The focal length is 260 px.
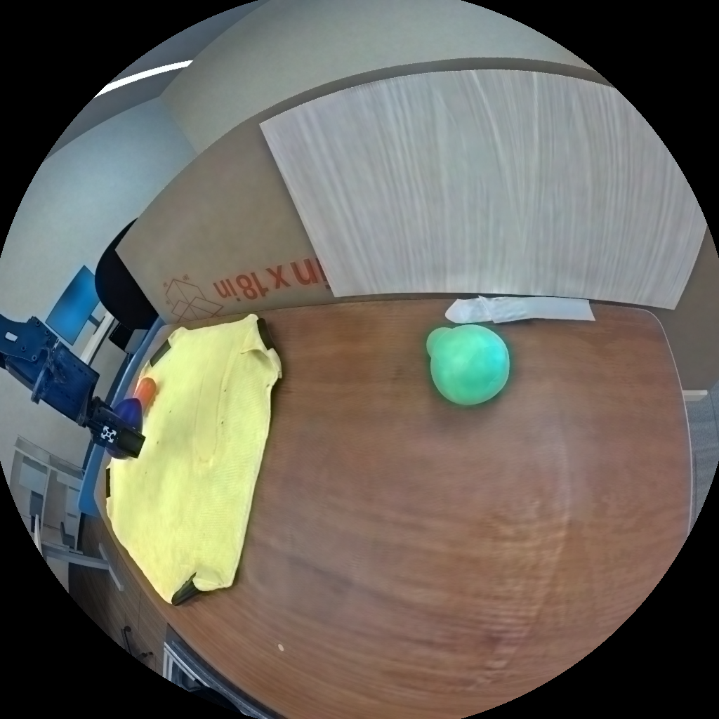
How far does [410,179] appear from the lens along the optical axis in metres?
0.118

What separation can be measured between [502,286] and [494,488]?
13.0 cm

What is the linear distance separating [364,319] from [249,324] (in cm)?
12.0

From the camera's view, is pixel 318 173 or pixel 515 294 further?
pixel 515 294

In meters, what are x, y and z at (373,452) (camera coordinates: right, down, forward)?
(0.008, 0.052, 0.137)

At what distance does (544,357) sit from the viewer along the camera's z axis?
12.8cm

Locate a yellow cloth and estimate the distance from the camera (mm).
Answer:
(210,374), 225 mm

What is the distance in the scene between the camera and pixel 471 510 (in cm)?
10.2

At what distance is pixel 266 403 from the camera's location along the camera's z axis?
17.6cm

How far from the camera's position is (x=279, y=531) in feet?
0.414

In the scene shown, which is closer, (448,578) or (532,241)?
(448,578)

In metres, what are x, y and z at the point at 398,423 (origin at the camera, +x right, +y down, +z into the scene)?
(0.022, 0.036, 0.141)

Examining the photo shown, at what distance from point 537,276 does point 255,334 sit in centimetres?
22.1

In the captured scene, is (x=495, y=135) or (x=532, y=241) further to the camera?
(x=532, y=241)

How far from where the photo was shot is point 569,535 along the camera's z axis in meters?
0.074

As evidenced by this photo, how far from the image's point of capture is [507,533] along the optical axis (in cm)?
8.9

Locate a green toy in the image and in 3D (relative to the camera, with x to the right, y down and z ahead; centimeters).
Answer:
[484, 366], at (5.4, 0.3, 10.2)

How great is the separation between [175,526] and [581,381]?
31.2 centimetres

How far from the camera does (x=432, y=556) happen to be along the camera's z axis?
0.096 meters
